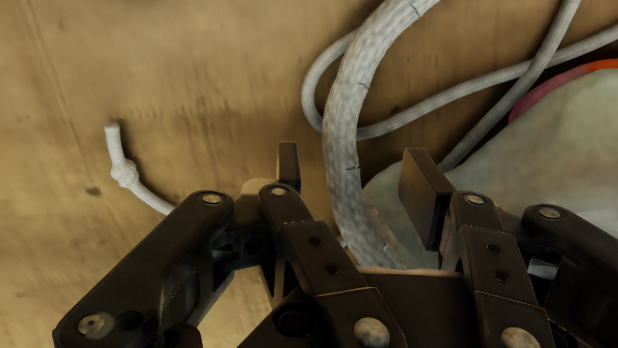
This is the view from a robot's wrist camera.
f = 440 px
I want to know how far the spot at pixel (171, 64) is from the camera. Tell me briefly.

About 17.6 centimeters.

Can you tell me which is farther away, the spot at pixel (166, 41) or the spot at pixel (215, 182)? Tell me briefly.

The spot at pixel (215, 182), I'd say.

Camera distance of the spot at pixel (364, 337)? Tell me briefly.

Approximately 7.5 centimeters.

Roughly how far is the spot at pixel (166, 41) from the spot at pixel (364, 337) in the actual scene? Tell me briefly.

Around 14.2 centimeters, point to point.

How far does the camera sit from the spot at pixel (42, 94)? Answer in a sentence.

The depth is 17.6 centimeters.

